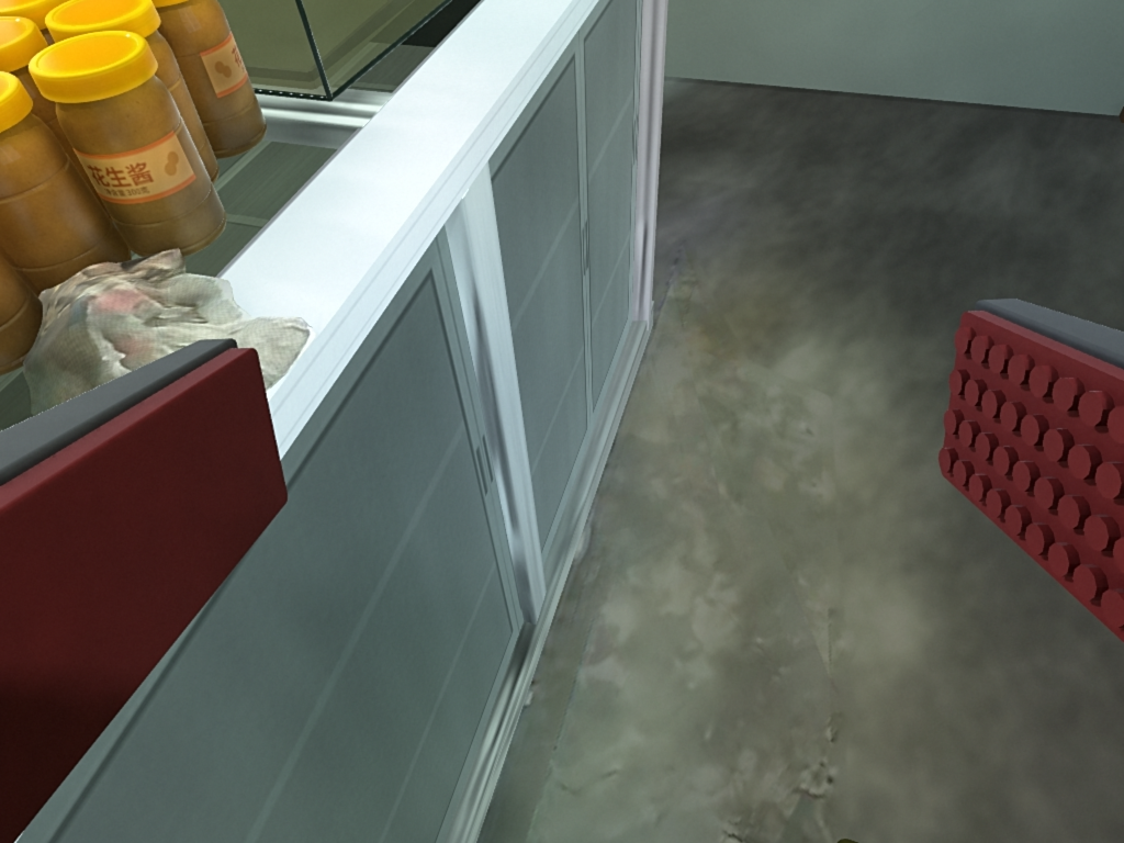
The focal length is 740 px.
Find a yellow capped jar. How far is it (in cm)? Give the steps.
Pixel: (122, 168)
Opposite edges: (96, 191), (194, 146)
Span in the image = √((194 − 96)² + (191 − 146)²) = 108 px
True span ≈ 5.9 cm
Distance from the camera = focal length × true span ÷ span in the image = 740 × 5.9 ÷ 108 = 40.4 cm
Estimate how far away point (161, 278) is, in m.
0.419
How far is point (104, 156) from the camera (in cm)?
39.6
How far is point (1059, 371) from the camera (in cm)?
7.0
